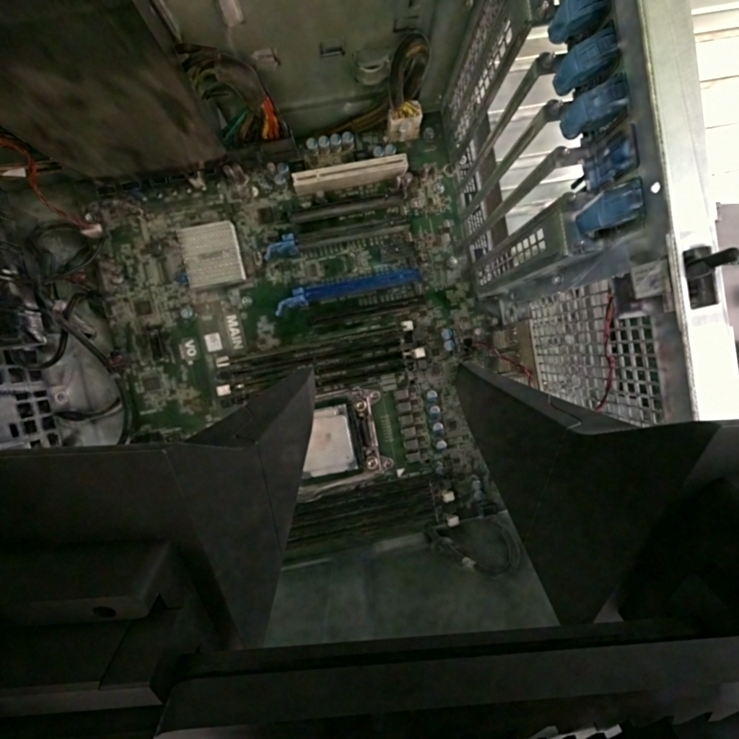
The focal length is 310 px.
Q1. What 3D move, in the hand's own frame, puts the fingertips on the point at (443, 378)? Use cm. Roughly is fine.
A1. right: 6 centimetres, down: 7 centimetres, forward: 12 centimetres

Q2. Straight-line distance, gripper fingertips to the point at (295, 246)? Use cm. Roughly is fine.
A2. 16 centimetres

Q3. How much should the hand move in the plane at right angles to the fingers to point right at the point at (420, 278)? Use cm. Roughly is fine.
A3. right: 4 centimetres, up: 1 centimetre

